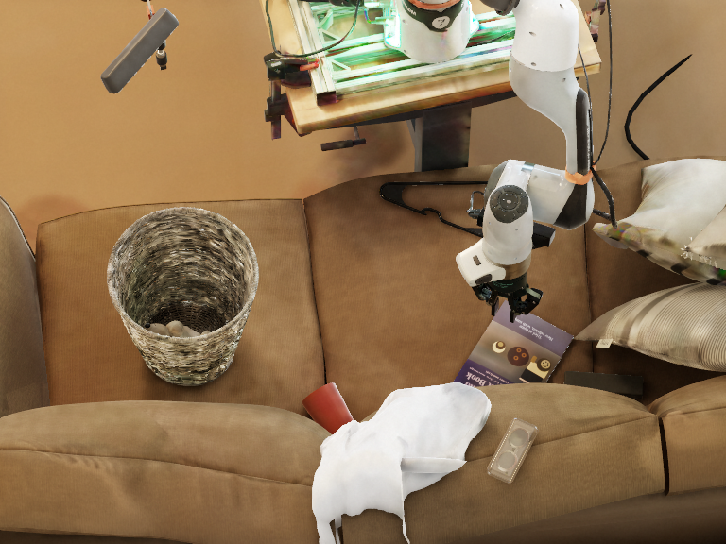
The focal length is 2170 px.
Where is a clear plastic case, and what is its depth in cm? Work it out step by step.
Location: (515, 436)
Edges: (499, 443), (525, 457)
Span in the image = √((525 − 499)² + (457 − 443)²) = 30 px
True span ≈ 4.8 cm
Distance = focal length × true span ÷ span in the image = 2170 × 4.8 ÷ 30 = 347.2 cm
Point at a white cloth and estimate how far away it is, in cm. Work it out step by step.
Location: (358, 467)
Edges: (341, 425), (427, 486)
Span in the image = √((427 − 341)² + (486 − 425)²) = 105 px
True span ≈ 17.5 cm
Distance = focal length × true span ÷ span in the image = 2170 × 17.5 ÷ 105 = 361.7 cm
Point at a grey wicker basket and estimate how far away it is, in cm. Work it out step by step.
Location: (180, 365)
Edges: (151, 370), (204, 209)
Span in the image = √((204 − 151)² + (370 − 209)²) = 169 px
True span ≈ 32.7 cm
Distance = focal length × true span ÷ span in the image = 2170 × 32.7 ÷ 169 = 419.9 cm
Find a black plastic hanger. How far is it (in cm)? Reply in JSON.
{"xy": [394, 196], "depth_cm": 434.5}
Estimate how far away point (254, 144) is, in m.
5.012
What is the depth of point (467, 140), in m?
4.342
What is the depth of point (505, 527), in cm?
359.2
